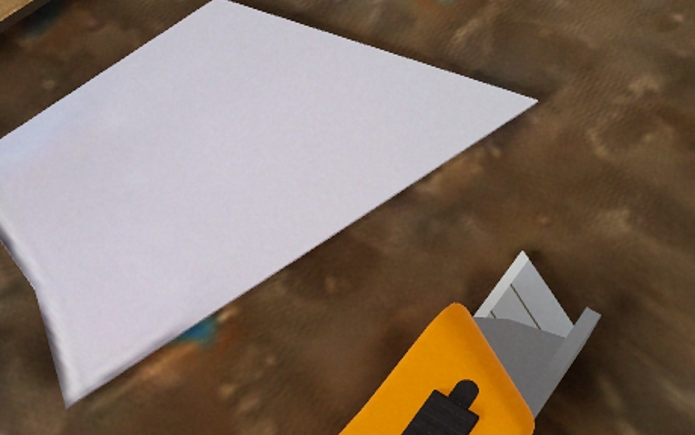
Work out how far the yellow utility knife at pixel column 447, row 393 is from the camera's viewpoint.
0.216m
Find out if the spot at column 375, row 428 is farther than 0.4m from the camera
no
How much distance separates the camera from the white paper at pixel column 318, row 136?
0.259m
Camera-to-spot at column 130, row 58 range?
0.270m
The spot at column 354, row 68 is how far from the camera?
0.270m
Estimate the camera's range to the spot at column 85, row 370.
0.228m
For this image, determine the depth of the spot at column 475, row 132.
0.260m
